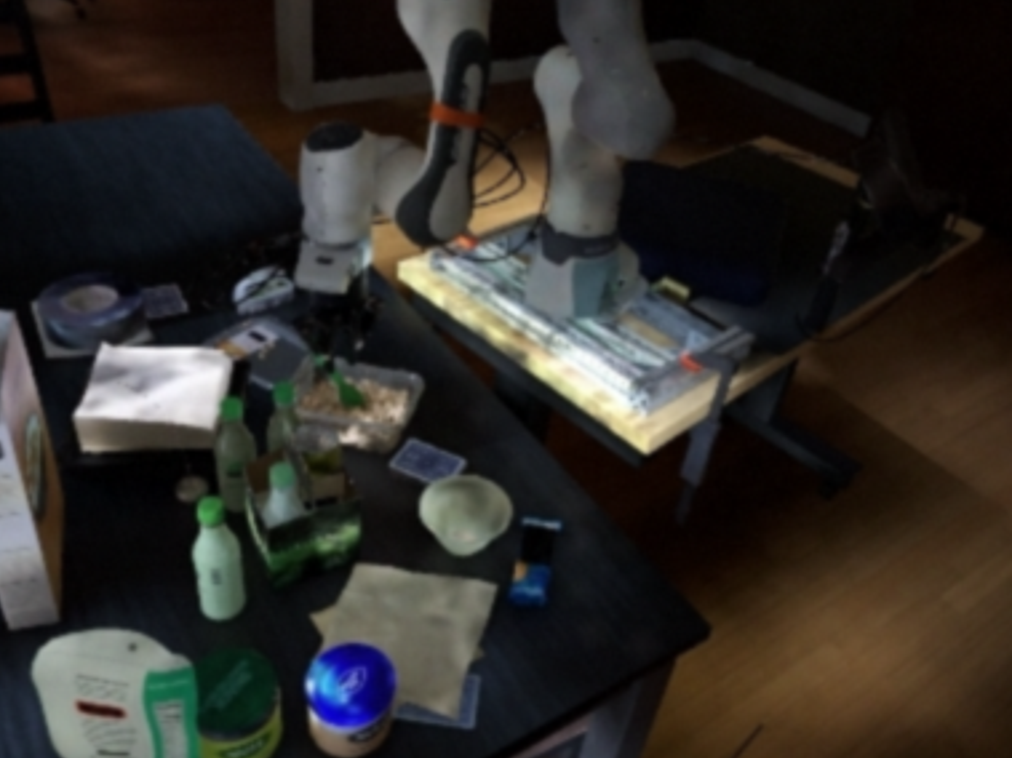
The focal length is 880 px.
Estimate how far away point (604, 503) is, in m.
2.251
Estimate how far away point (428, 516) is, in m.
1.098
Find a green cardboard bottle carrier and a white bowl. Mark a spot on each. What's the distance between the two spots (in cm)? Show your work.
Green cardboard bottle carrier: at (316, 543), depth ≈ 102.8 cm
White bowl: at (495, 511), depth ≈ 112.2 cm
Offset across the image ≈ 20.9 cm
Depth offset = 112.2 - 102.8 = 9.4 cm
Straight-line distance = sqrt(offset across the image^2 + depth offset^2) = sqrt(20.9^2 + 9.4^2) = 22.9 cm
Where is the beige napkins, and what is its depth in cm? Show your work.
Location: (447, 636)
Edge pixels: (336, 606), (472, 651)
Size in the image = sqrt((472 - 336)^2 + (651 - 606)^2) = 143 px
Real size ≈ 16.6 cm
Depth = focal length * real size / size in the image = 880 * 16.6 / 143 = 102.2 cm
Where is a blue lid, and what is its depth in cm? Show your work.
Location: (356, 700)
Edge pixels: (304, 684), (394, 684)
Size in the image = 394 - 304 = 90 px
Real size ≈ 8.9 cm
Depth = focal length * real size / size in the image = 880 * 8.9 / 90 = 87.0 cm
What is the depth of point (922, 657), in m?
1.972
